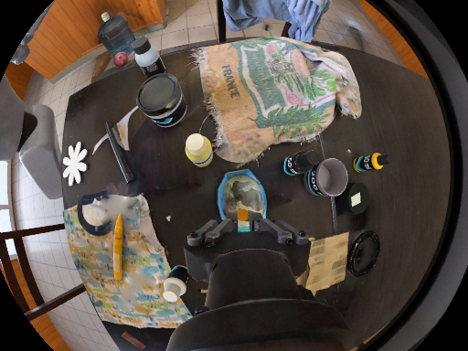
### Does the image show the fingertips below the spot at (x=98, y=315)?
No.

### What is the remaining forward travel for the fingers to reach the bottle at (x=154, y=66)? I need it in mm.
About 57 mm.

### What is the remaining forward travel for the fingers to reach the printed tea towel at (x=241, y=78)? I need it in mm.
About 105 mm.

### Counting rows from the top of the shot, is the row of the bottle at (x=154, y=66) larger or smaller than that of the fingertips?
The row number is smaller for the bottle at (x=154, y=66).

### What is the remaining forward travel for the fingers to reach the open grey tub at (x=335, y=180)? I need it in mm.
About 61 mm.

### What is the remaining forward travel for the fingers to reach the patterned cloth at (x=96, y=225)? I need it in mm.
About 26 mm.

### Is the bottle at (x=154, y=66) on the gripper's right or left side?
That's left.

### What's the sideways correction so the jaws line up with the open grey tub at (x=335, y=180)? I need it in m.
For the open grey tub at (x=335, y=180): 0.176 m right.

